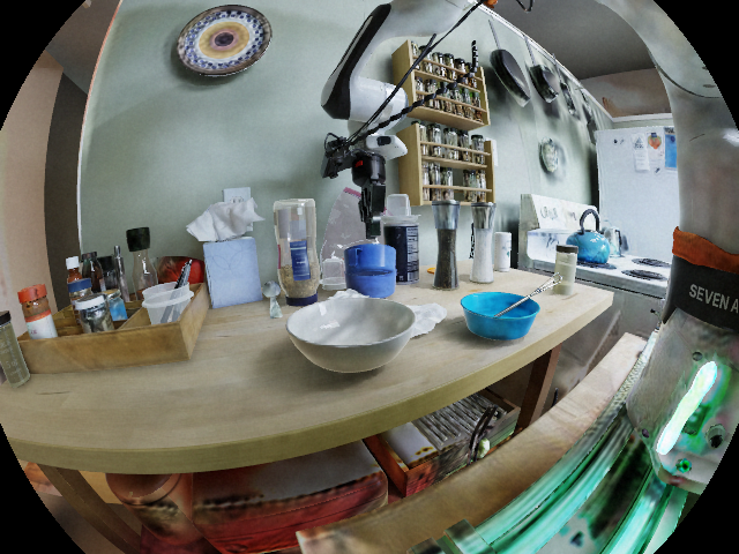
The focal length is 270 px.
What's the length of the vector from the crumpled white tissue at column 215, row 229 to the grey bowl at column 348, row 334? Reply in plain English. 37.6 cm
Depth comparison between point column 440, row 471 and the grey bowl at column 348, row 334: which is farther? Reply in plain English. The more distant is point column 440, row 471.
Between point column 169, row 431 and the blue kettle at column 587, row 246, what's the distance? Reply in plain English. Estimated: 114.2 cm.
How far into the scene is the crumpled white tissue at column 215, row 229, counting from the camera? Reply in plain English. The crumpled white tissue at column 215, row 229 sits about 50.3 cm away.
Tell me the distance from the viewpoint to point column 218, row 252. Reply in plain English. 48.3 cm, roughly.
the depth at the blue kettle at column 587, row 246? Reply in plain English. Looks like 75.5 cm.
So how far away from us is the pepper grinder at column 445, row 222 in this picture? Reply in plain English. About 54.1 cm from the camera.
